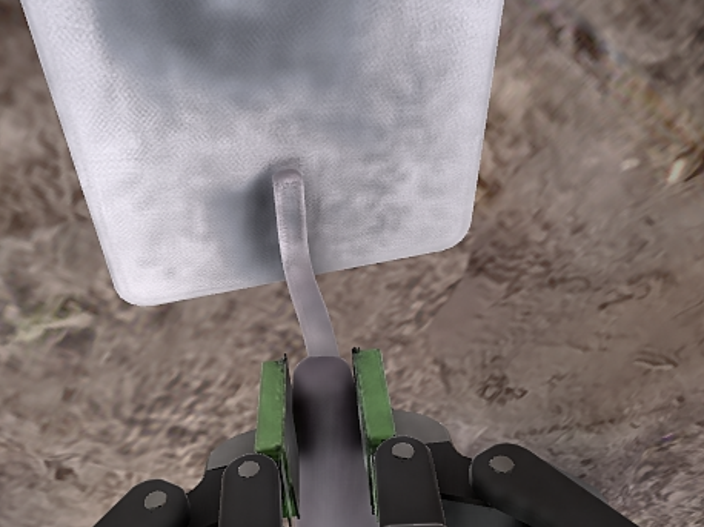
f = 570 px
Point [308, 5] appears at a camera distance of 13.5 centimetres.
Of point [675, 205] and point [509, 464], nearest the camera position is point [509, 464].
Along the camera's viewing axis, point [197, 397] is 34.7 centimetres out.
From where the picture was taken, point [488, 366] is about 41.5 centimetres away.
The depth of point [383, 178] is 17.0 centimetres.
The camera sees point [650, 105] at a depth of 31.0 centimetres.
